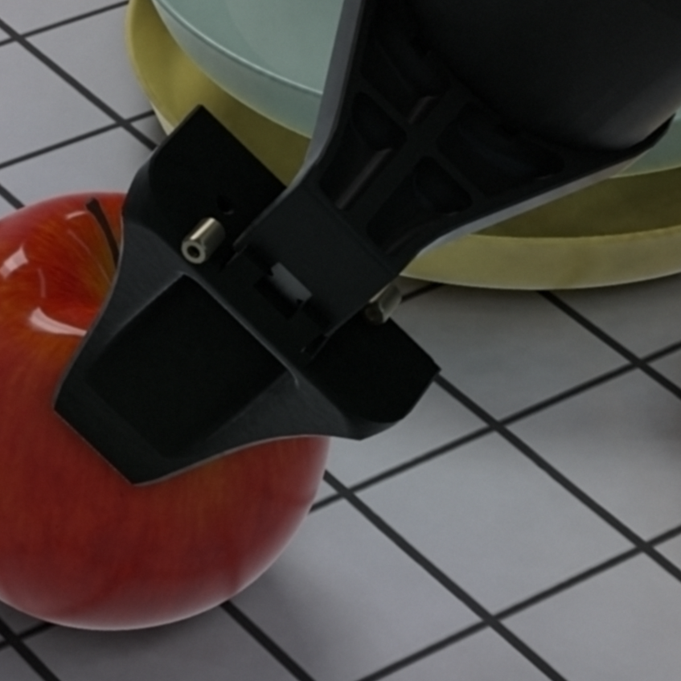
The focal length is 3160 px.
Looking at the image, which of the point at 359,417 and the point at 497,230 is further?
the point at 497,230

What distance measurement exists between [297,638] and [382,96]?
0.533ft

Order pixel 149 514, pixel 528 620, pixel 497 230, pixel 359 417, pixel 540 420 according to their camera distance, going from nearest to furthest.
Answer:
pixel 359 417
pixel 149 514
pixel 528 620
pixel 540 420
pixel 497 230

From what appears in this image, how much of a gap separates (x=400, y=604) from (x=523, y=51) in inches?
6.57

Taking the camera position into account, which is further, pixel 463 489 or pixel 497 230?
pixel 497 230

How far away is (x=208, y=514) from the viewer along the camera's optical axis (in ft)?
1.870

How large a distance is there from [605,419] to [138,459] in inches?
6.61

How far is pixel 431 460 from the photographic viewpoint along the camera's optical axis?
2.156 feet

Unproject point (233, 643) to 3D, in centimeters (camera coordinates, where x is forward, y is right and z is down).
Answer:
(60.9, -2.1, 5.8)

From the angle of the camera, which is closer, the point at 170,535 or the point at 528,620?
the point at 170,535

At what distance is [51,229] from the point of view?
586 mm

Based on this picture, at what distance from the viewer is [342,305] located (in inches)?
18.47

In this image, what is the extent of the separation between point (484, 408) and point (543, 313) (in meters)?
0.038

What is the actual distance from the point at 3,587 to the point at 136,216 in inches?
5.14

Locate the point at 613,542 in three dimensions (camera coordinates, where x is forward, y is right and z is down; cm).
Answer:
(63.7, 5.5, 4.1)

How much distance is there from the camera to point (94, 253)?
587 millimetres

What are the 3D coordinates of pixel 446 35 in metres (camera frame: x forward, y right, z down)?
(0.490, 0.016, -0.047)

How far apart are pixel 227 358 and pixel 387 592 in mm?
128

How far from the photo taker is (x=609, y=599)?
2.043 ft

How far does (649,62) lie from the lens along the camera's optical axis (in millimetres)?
482

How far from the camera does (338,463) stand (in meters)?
0.656

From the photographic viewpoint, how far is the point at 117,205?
596 mm

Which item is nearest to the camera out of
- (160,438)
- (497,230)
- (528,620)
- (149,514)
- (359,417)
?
(359,417)
